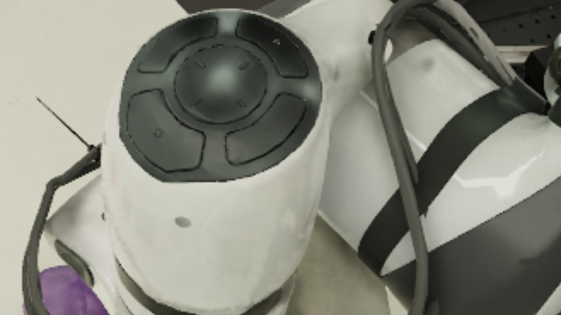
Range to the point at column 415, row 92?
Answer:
About 30.9 cm
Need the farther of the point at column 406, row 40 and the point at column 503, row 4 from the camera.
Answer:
The point at column 503, row 4
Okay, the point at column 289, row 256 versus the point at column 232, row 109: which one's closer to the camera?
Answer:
The point at column 232, row 109
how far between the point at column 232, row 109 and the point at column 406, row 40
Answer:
About 10.5 cm
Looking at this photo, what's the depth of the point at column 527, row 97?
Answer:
About 32.5 cm
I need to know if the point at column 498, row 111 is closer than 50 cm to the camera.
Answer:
Yes
